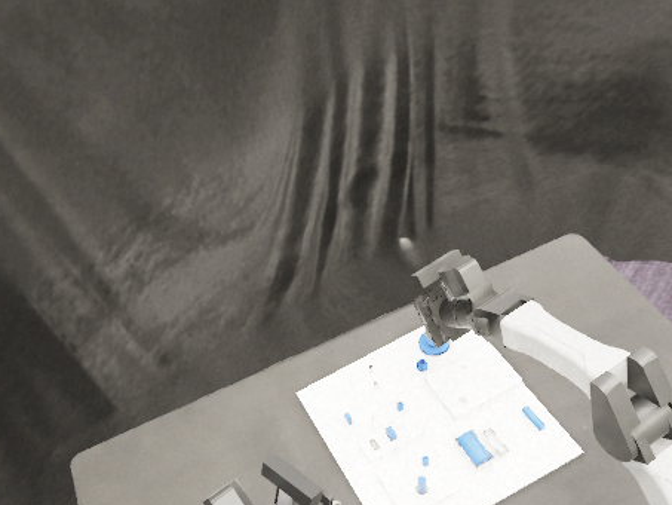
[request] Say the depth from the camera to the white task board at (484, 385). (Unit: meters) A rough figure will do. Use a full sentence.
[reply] From the lens, the white task board at (484, 385) is about 1.2 m away.
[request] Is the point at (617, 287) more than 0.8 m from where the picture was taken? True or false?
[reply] true
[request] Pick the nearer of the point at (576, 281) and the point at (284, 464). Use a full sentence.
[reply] Of the point at (576, 281) and the point at (284, 464), nearest the camera position is the point at (284, 464).
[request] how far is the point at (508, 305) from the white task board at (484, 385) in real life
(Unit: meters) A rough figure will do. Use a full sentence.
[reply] The distance of the white task board at (484, 385) from the point at (508, 305) is about 0.3 m.
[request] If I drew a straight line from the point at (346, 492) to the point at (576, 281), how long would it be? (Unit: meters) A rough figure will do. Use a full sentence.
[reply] As the crow flies, the point at (346, 492) to the point at (576, 281) is 0.7 m.
